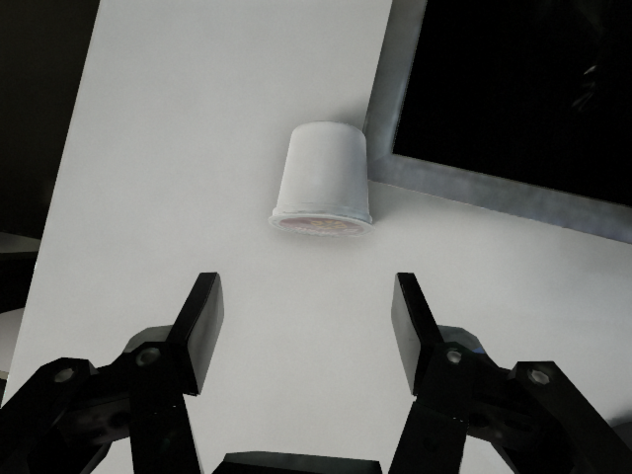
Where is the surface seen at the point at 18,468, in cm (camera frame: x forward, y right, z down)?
(7.6, -6.0, 4.7)

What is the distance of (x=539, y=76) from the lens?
394mm

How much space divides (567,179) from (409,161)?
0.695 ft

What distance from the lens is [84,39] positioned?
1.064m

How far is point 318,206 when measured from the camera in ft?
0.504

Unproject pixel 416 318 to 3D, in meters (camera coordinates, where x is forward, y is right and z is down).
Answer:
(0.114, 0.030, 0.025)

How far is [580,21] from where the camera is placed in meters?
0.348

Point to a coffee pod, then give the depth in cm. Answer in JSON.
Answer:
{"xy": [327, 202], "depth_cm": 15.5}

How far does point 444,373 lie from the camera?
3.59 inches

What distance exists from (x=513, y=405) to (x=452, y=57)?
521 mm

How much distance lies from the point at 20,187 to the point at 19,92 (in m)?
0.269

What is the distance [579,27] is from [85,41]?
120.5cm

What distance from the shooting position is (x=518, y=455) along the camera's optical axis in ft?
0.313

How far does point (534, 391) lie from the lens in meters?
0.087

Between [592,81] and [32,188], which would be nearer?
[592,81]

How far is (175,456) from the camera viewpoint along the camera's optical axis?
0.227 feet

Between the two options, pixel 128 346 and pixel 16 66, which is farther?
pixel 16 66

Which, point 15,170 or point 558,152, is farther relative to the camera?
point 15,170
